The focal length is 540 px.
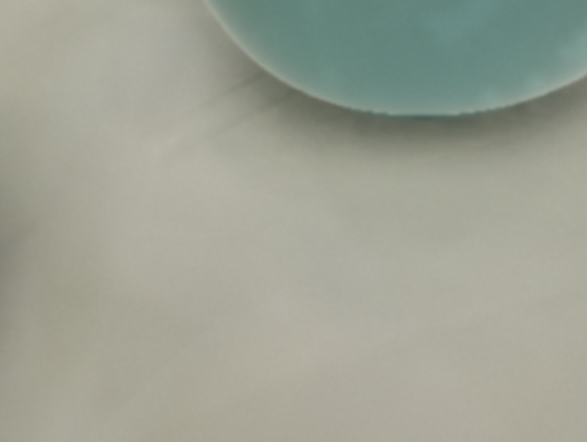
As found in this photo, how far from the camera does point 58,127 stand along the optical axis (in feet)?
0.344

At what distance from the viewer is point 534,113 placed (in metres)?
0.088

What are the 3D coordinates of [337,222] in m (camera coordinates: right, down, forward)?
(0.007, 0.000, 0.083)

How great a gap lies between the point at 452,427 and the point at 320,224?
0.032 m

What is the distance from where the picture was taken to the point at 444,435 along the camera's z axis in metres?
0.065

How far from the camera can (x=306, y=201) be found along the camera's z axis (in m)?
0.086

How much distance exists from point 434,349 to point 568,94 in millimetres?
50

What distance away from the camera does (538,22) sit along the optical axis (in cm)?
5.9

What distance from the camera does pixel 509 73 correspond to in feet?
0.225

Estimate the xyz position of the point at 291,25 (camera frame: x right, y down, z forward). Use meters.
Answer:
(0.000, -0.026, 0.067)

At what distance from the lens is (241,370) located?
73 millimetres

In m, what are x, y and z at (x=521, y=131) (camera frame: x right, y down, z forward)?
(0.036, -0.015, 0.087)

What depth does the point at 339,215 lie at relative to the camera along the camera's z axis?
0.275 feet

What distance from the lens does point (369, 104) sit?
80 mm
